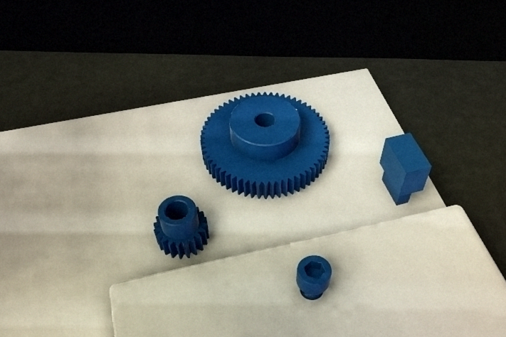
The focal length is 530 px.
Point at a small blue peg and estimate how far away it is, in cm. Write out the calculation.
Position in the image: (312, 276)
Endpoints: (296, 277), (330, 277)
Span in pixels = 330 − 296 = 34 px
Physical span ≈ 1.3 cm
Distance from the camera = focal length × physical span / span in pixels = 530 × 1.3 / 34 = 20.3 cm
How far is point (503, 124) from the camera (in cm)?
28.9
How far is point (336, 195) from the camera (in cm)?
25.0
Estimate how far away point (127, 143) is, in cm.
26.5
